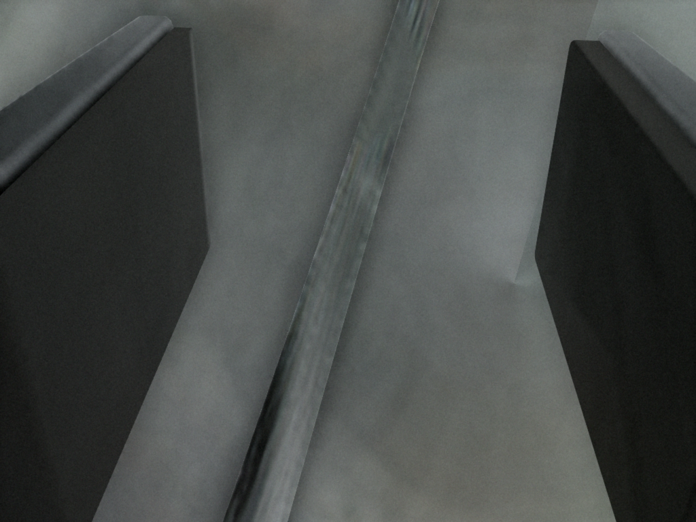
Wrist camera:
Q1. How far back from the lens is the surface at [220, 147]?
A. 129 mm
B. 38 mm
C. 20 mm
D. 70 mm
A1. A. 129 mm

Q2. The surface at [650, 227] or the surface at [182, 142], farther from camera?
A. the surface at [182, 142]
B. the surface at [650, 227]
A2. A. the surface at [182, 142]

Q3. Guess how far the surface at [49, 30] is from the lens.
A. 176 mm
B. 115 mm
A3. B. 115 mm

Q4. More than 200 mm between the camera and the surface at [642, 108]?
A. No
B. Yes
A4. A. No

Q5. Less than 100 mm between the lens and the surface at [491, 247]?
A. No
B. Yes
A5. A. No

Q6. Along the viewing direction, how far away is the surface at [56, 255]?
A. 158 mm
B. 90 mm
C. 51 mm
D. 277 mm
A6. C. 51 mm

